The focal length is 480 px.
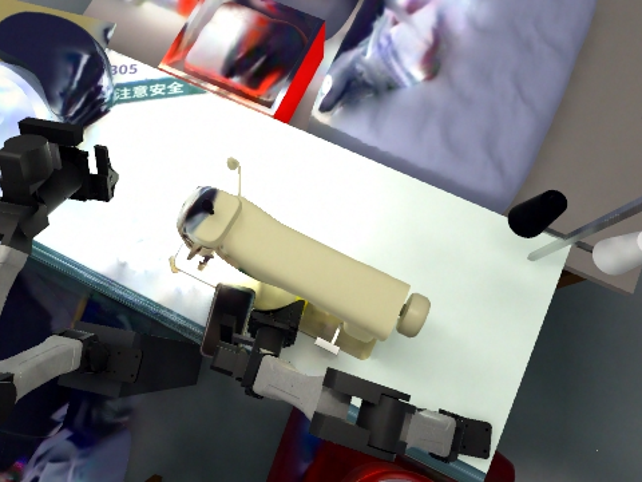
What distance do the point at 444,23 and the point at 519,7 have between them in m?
0.193

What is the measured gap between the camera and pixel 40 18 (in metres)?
1.160

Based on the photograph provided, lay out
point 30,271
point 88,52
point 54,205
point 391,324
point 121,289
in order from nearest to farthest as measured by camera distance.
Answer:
1. point 54,205
2. point 391,324
3. point 121,289
4. point 88,52
5. point 30,271

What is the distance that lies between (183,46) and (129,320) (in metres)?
0.938

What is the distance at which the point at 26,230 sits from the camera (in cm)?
63.6

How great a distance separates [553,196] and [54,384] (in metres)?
1.157

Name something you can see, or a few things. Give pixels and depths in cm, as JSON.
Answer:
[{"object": "cream sewing machine", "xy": [318, 280], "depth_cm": 84.8}]

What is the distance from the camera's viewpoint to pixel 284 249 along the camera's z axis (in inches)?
33.97

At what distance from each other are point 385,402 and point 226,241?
0.401 m

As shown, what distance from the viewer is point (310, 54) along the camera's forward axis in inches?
49.14

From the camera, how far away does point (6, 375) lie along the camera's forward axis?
2.170 ft

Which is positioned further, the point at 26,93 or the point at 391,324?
the point at 26,93

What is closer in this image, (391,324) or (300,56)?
(391,324)

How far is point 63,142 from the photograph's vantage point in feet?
2.310

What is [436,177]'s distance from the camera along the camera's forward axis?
119.2cm

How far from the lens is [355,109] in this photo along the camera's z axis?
1.196m

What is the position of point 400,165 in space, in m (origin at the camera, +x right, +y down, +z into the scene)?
(0.194, -0.186, 1.203)

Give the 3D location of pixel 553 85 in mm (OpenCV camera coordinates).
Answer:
(561, -379, 1222)
